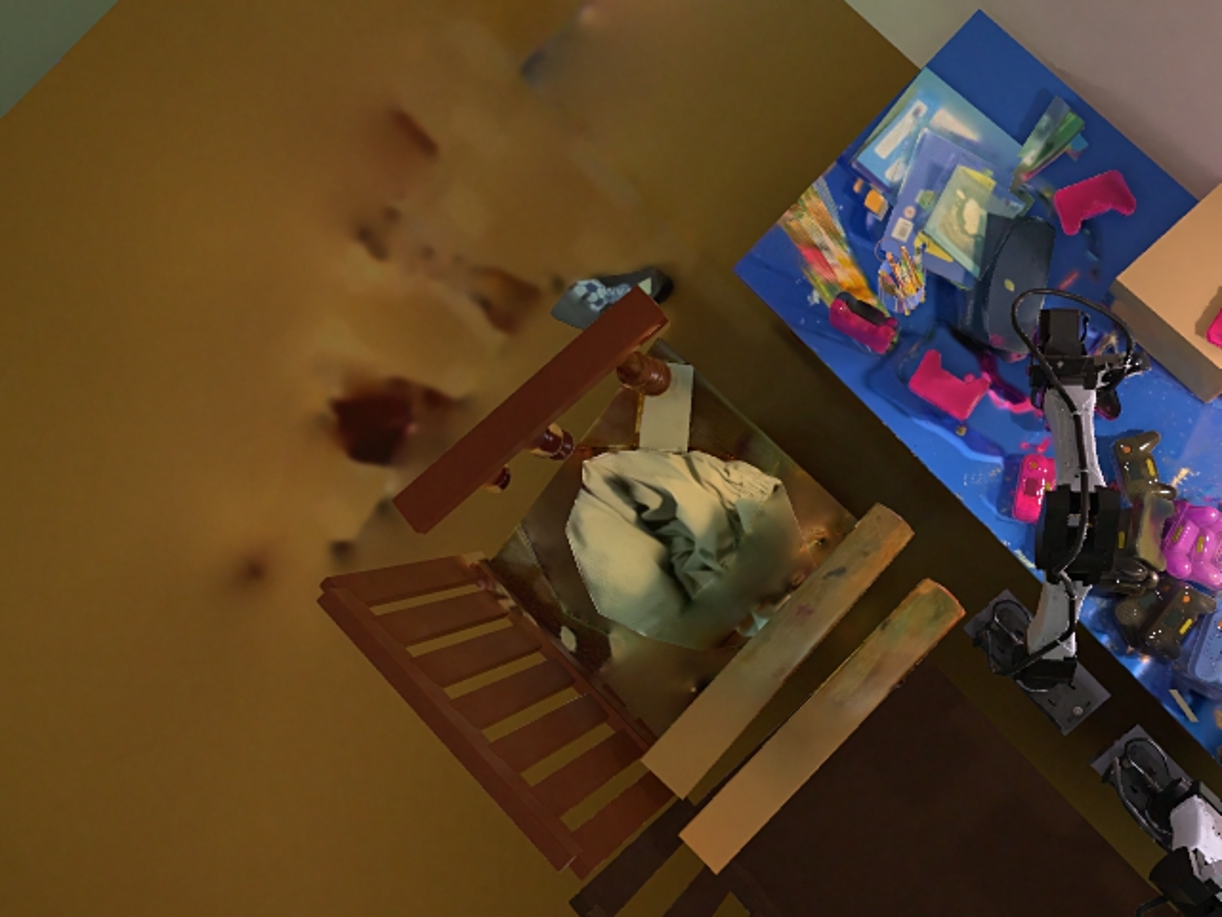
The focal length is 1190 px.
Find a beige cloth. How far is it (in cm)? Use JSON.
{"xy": [644, 539], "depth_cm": 216.9}
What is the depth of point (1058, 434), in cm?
159.5
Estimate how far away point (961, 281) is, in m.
1.966
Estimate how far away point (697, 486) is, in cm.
217.7
